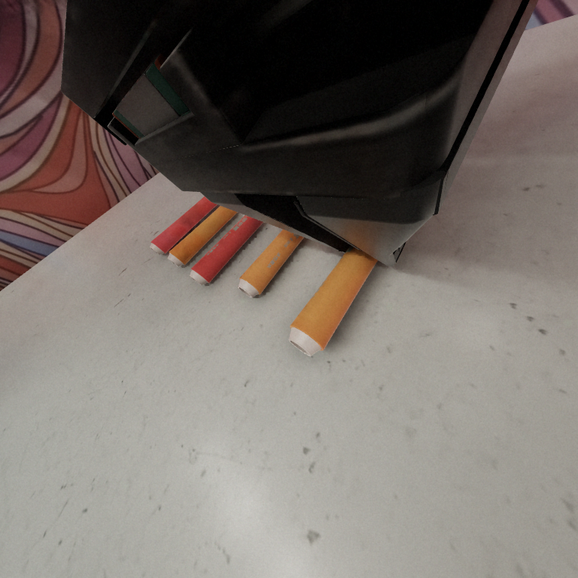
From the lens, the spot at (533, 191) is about ninety-nine millimetres away.
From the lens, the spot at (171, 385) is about one hundred seven millimetres away.
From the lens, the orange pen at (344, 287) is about seventy-eight millimetres away.
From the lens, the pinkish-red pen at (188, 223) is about two hundred five millimetres away.
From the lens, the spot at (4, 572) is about eighty-two millimetres away.
